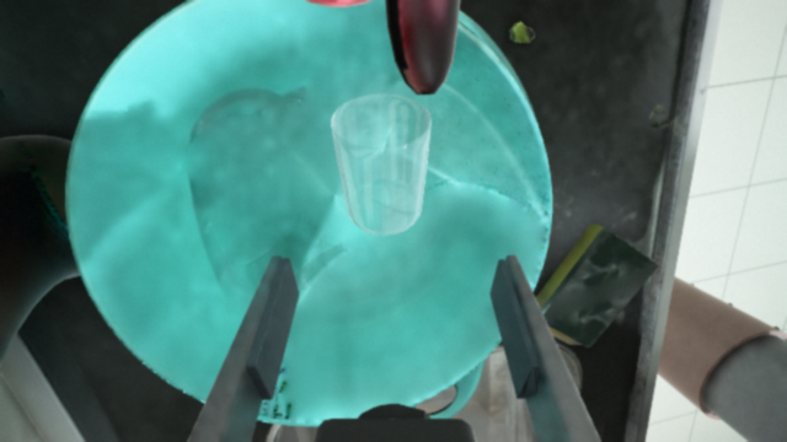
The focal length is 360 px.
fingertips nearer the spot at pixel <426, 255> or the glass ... the glass
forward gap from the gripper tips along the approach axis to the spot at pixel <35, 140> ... 9.6 centimeters
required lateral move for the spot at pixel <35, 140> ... left
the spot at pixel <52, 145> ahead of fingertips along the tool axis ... 9.6 centimeters
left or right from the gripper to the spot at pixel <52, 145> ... left
